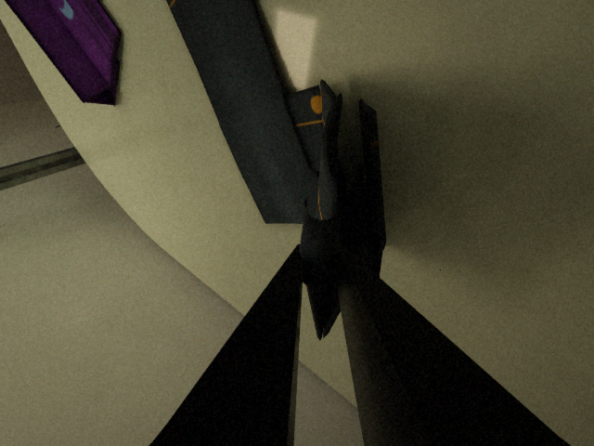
more distant: the folded trousers at x=253, y=106 or the spot at pixel x=246, y=248 = spot at pixel x=246, y=248
distant one of the spot at pixel x=491, y=60, the purple cloth at x=83, y=29 = purple cloth at x=83, y=29
nearer of the spot at pixel x=438, y=176 and the spot at pixel x=264, y=199 = spot at pixel x=438, y=176
